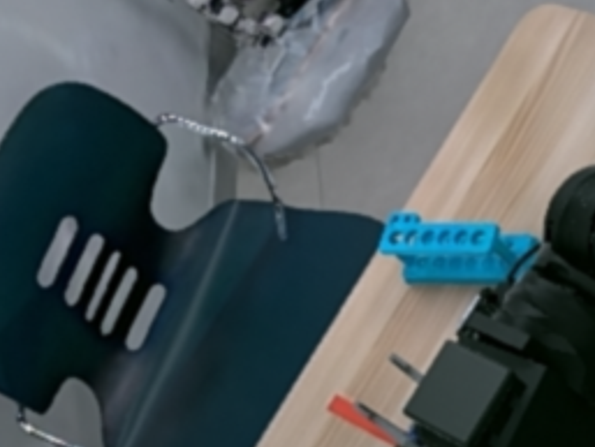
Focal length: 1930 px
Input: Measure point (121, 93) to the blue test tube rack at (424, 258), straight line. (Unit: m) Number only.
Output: 1.34
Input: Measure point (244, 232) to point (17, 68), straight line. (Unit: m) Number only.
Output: 0.56
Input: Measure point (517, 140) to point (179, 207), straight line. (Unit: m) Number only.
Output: 1.33
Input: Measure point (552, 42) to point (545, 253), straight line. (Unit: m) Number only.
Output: 0.87
